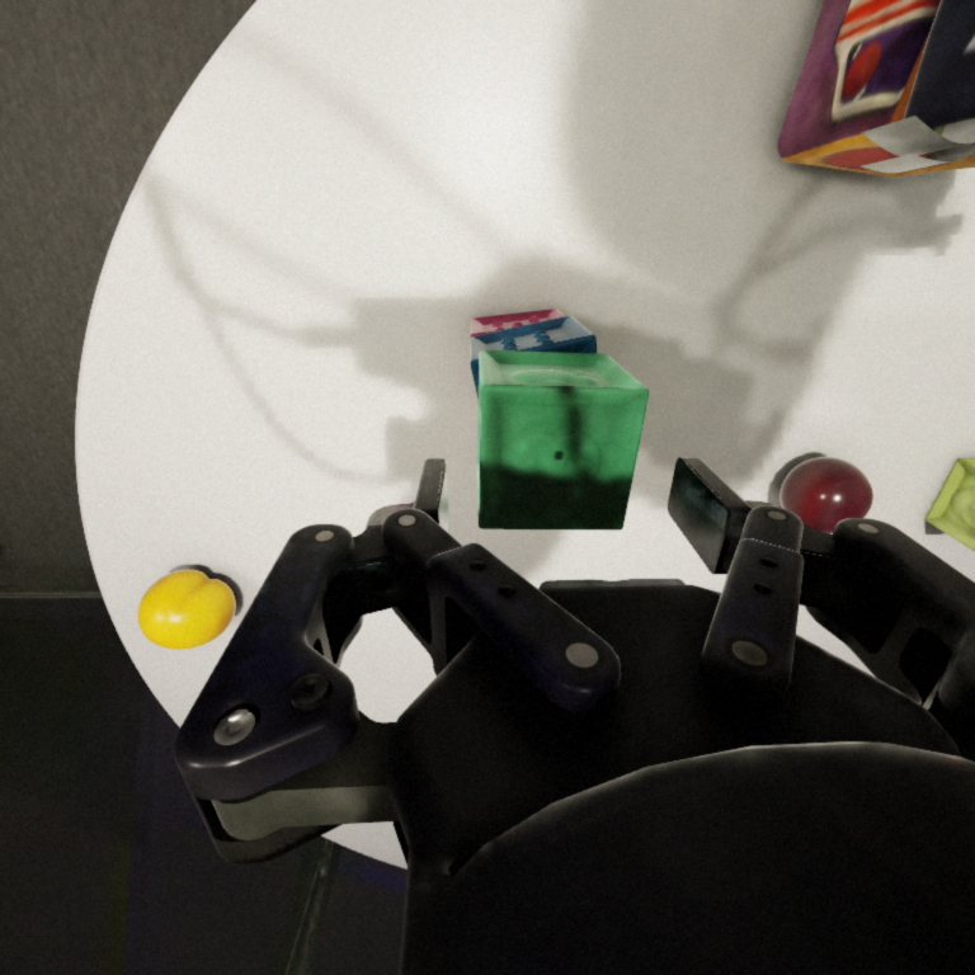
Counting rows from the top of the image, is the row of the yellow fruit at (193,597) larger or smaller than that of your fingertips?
larger
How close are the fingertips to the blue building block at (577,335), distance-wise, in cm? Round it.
7 cm
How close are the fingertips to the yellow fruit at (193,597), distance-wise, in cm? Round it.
31 cm
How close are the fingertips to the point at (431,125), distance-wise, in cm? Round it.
21 cm
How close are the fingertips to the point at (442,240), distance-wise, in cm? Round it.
18 cm
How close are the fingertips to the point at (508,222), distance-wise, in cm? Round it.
18 cm
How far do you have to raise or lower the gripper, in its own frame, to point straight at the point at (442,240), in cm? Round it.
7 cm up
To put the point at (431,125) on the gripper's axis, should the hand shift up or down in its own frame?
up
